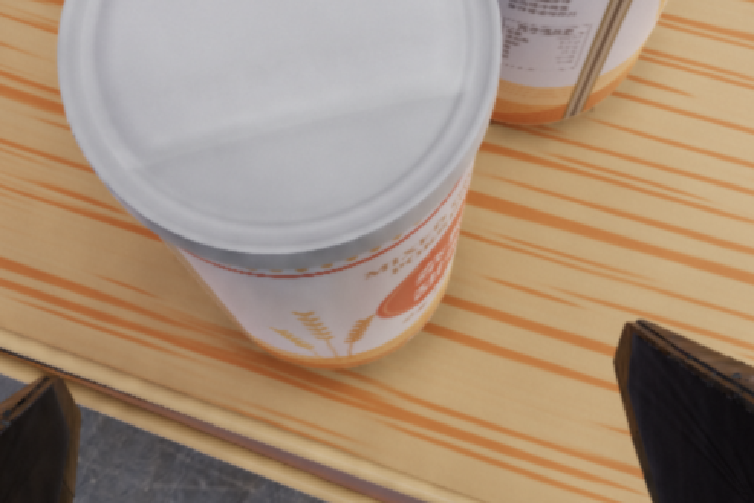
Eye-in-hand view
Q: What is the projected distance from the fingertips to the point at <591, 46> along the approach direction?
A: about 92 mm
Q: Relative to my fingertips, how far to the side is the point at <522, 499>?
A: right: 47 mm
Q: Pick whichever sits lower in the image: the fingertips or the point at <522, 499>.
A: the point at <522, 499>
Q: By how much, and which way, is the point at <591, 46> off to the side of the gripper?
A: right: 64 mm
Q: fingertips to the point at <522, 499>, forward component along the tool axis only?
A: about 23 mm
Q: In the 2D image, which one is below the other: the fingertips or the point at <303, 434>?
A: the point at <303, 434>
